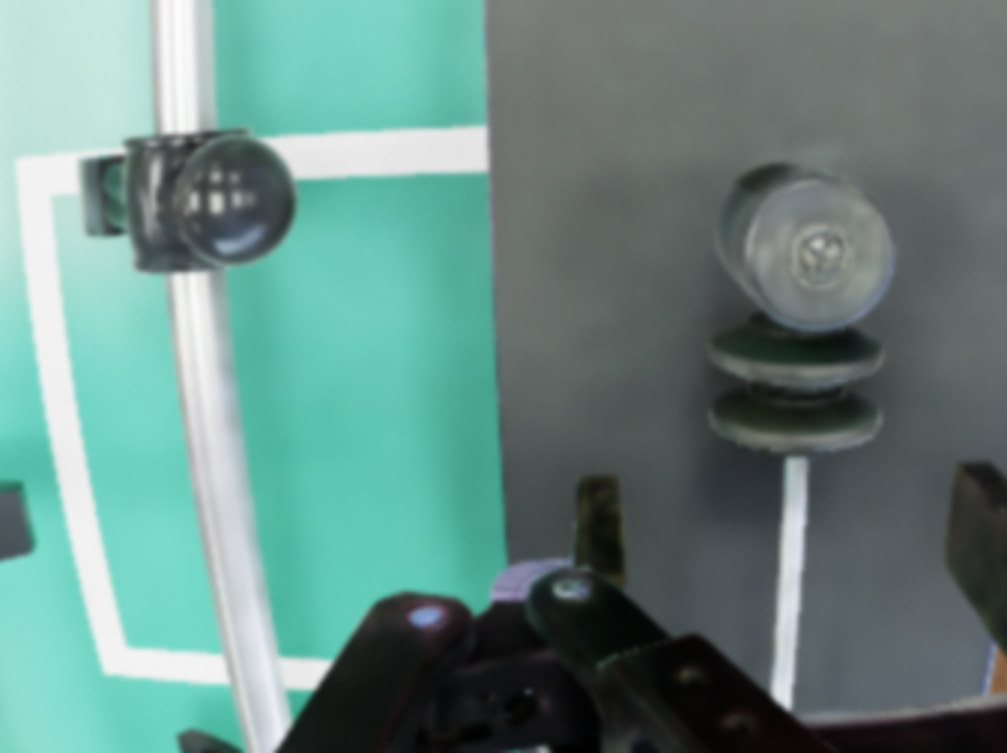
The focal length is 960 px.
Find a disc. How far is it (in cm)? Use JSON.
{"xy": [820, 369], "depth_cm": 15.6}
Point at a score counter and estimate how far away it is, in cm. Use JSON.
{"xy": [796, 270], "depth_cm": 15.4}
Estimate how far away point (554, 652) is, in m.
0.112
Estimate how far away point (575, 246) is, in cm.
18.5
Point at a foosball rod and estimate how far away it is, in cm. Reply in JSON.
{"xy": [225, 186], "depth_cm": 19.3}
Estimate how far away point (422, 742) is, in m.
0.114
